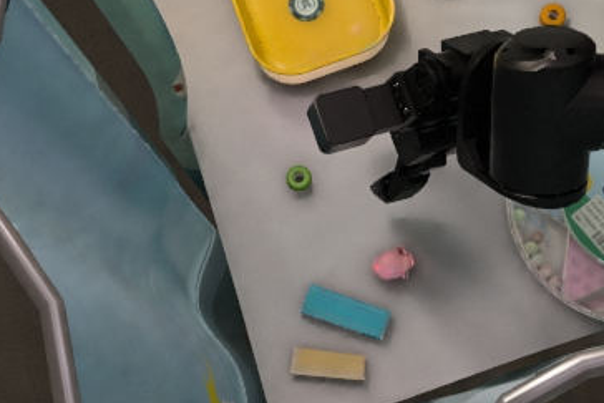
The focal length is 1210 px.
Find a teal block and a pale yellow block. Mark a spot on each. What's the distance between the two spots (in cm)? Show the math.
Teal block: at (319, 299), depth ≈ 130.2 cm
Pale yellow block: at (342, 369), depth ≈ 128.6 cm
Difference in the image plane ≈ 7.7 cm
Depth difference = 130.2 - 128.6 = 1.6 cm
Distance = √(difference in the image plane² + depth difference²) = √(7.7² + 1.6²) = 7.9 cm
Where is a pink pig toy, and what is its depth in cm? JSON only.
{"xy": [390, 259], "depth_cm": 128.8}
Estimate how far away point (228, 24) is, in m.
1.38
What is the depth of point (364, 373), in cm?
128.2
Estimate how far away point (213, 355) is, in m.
1.14
